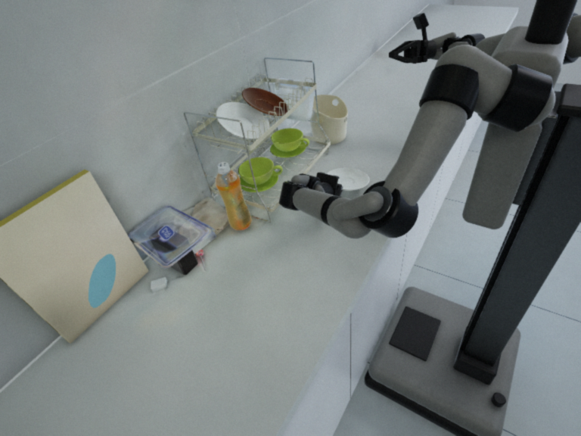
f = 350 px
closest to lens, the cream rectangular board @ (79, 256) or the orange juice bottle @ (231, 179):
the cream rectangular board
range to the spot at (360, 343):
47.6 in
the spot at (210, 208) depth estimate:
42.7 in
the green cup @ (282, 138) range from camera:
49.4 in
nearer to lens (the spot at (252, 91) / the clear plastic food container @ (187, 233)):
the clear plastic food container @ (187, 233)
